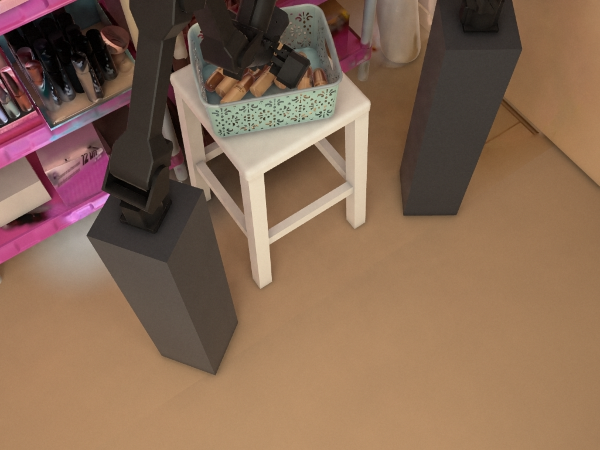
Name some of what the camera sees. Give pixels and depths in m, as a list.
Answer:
- pale mint-green basket (222, 127): 1.283 m
- cosmetic container (51, 95): 1.396 m
- white stool (290, 141): 1.313 m

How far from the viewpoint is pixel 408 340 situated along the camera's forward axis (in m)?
1.642

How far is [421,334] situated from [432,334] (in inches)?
1.00

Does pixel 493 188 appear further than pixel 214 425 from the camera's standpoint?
Yes

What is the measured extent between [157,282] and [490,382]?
2.818 feet

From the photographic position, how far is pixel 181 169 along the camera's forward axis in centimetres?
181.6

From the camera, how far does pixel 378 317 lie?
1.671 m

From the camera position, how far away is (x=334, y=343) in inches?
64.60

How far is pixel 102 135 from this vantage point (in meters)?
1.732

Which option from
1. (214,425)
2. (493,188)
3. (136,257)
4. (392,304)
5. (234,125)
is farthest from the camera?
(493,188)

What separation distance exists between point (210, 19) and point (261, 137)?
35.5cm

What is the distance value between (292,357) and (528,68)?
0.988m

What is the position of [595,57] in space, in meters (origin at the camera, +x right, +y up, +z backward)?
(0.697, 0.394, -1.607)

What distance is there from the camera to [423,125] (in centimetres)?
148.1

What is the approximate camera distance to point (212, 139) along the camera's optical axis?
5.888 feet

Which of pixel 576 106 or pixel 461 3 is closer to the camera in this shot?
pixel 461 3

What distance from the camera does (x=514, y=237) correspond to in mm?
1771

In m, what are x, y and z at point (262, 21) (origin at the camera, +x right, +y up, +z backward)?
(-0.062, 0.340, -1.139)
